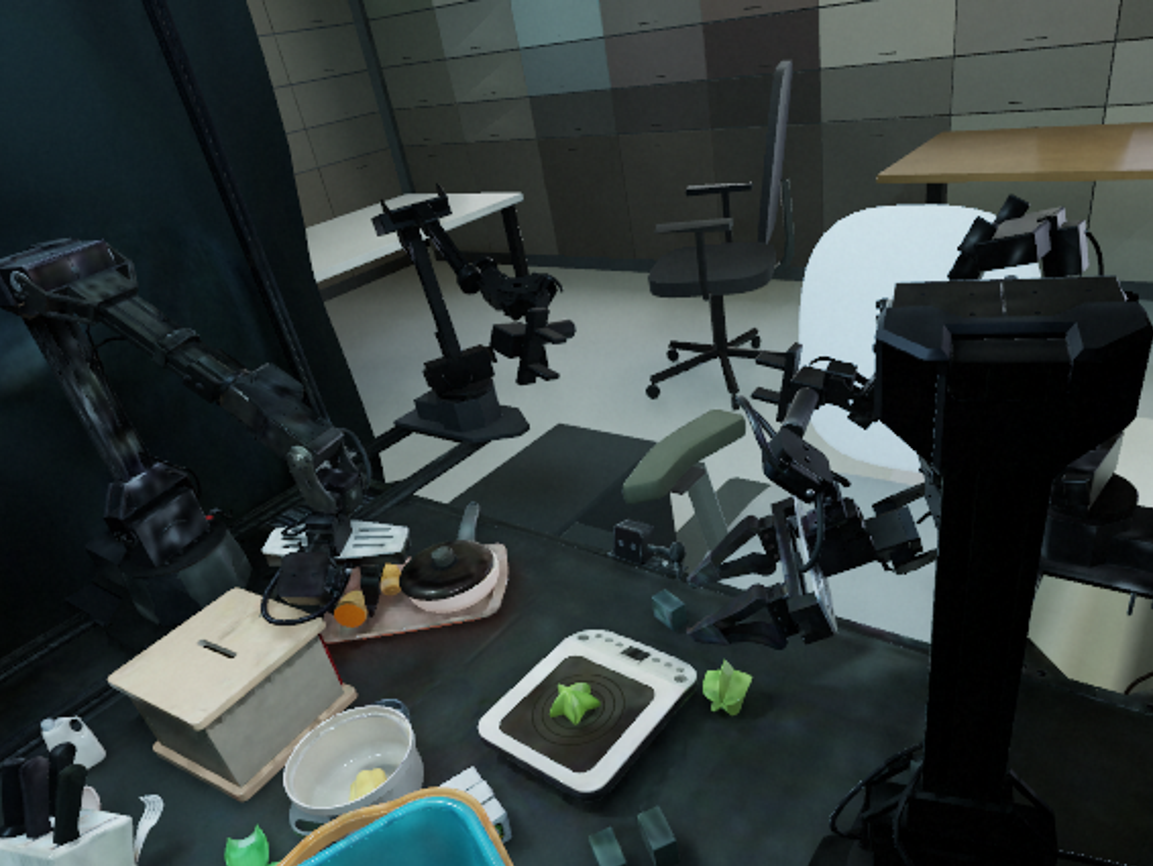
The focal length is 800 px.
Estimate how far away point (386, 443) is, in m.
1.386
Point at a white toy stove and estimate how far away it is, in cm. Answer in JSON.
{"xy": [656, 687], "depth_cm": 76.8}
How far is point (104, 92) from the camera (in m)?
0.962
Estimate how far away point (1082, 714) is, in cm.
71.6
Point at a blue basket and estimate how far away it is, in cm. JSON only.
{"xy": [443, 828], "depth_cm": 57.5}
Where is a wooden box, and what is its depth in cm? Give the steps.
Location: (231, 667)
Edges: (155, 753), (321, 636)
Size in the image = √((321 - 155)² + (753 - 636)²) = 203 px
Physical size ≈ 21.2 cm
Depth = focal length × physical size / size in the image = 800 × 21.2 / 203 = 83.5 cm
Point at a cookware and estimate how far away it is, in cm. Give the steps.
Location: (465, 571)
Edges: (399, 585), (492, 554)
Size in the image = √((492 - 399)² + (585 - 554)²) = 98 px
Physical size ≈ 11.5 cm
Depth = focal length × physical size / size in the image = 800 × 11.5 / 98 = 93.9 cm
